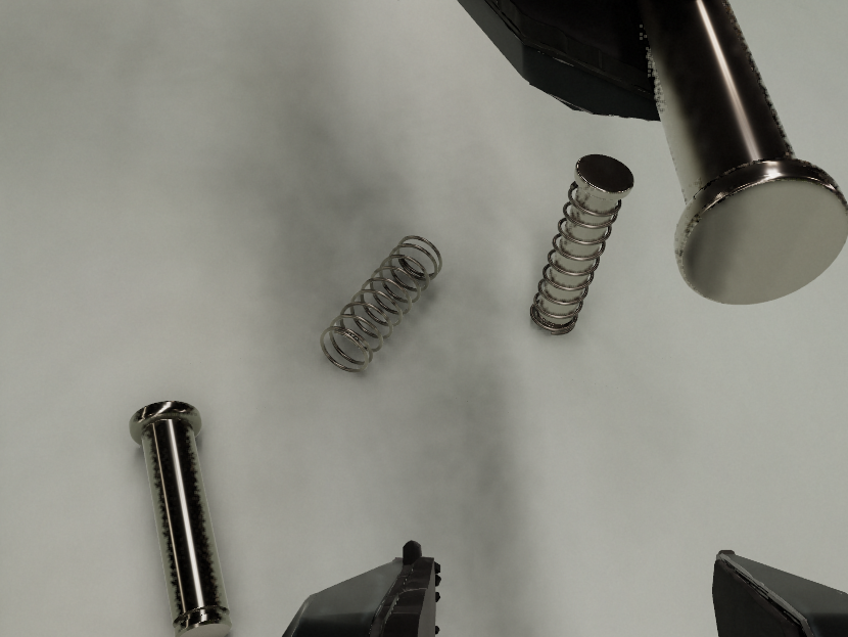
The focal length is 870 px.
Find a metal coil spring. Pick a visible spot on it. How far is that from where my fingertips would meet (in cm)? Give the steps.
Where the fingertips would meet: pixel (566, 569), depth ≈ 10.7 cm
Metal coil spring: pixel (427, 278), depth ≈ 26.9 cm
Ahead = object depth − fingertip depth = 26.9 − 10.7 = 16.2 cm
Right of the fingertips ≈ -3.5 cm
Down from the fingertips ≈ -6.1 cm
Straight-line distance = √(ahead² + right² + down²) = √(16.2² + (-3.5)² + (-6.1)²) = 17.7 cm
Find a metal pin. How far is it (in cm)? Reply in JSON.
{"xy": [710, 94], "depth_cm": 9.2}
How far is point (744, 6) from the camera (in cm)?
47.2
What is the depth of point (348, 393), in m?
0.25
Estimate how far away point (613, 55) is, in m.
0.12
